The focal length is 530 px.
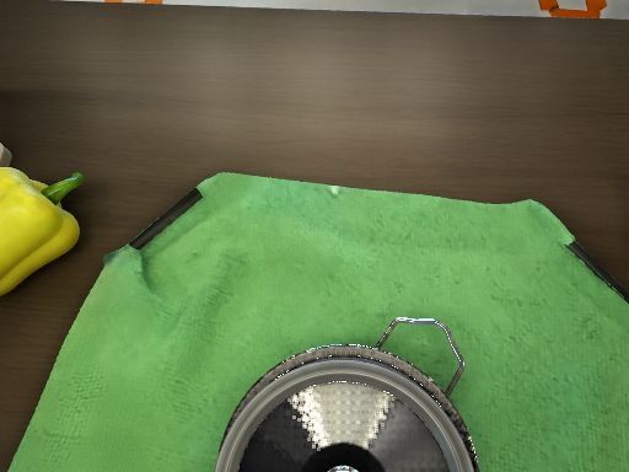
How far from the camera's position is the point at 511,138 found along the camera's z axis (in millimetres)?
295

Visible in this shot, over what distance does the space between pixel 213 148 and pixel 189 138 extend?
1.6 cm

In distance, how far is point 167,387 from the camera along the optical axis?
0.806 ft

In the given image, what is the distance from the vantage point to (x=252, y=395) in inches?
8.36

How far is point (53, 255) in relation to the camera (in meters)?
0.266

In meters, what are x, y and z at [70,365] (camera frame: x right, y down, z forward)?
(-0.114, 0.061, 0.247)

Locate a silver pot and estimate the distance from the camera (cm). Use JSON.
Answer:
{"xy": [342, 352], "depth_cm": 21.8}

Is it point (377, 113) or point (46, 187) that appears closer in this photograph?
point (46, 187)

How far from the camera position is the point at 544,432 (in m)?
0.229

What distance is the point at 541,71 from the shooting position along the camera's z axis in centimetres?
31.3

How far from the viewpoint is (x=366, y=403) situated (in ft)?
0.686

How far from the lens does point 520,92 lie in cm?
30.7

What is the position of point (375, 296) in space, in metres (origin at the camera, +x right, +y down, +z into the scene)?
(0.030, 0.030, 0.260)

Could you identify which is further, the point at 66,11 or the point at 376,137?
the point at 66,11

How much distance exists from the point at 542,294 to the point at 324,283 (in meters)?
0.105

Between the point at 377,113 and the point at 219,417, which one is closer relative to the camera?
the point at 219,417

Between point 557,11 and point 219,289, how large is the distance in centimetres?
130.6

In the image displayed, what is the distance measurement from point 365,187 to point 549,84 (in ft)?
0.421
